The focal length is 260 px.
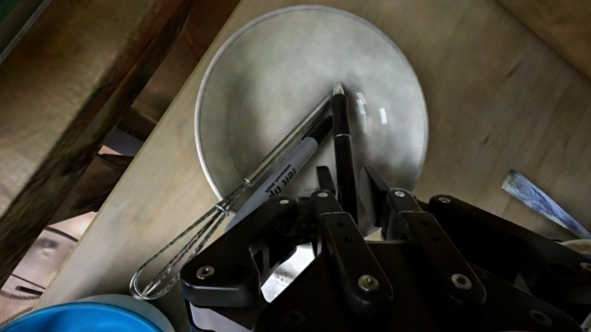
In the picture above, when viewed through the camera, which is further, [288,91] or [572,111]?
[572,111]

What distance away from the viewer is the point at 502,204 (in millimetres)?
244

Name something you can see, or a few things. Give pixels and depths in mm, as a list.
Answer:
- whisk (270, 160): 155 mm
- black pen (340, 141): 169 mm

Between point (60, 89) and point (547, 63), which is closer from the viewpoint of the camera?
point (60, 89)

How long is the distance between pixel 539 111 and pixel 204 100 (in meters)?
0.306

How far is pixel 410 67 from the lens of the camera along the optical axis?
16.4cm

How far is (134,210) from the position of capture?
7.20 inches

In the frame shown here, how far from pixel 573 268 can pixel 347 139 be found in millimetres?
115

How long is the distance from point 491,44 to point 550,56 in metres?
0.069

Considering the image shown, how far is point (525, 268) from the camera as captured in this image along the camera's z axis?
8.7 cm

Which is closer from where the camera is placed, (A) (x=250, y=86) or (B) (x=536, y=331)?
(B) (x=536, y=331)

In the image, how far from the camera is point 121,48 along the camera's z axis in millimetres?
223

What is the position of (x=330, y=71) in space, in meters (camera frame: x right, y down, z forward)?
(0.025, -0.069, 0.191)

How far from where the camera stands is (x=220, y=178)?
15.1 cm

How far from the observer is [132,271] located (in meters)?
0.183

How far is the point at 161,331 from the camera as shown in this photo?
149 mm

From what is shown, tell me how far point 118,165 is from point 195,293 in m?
0.505

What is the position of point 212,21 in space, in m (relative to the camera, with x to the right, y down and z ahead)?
(-0.332, -0.581, 1.053)
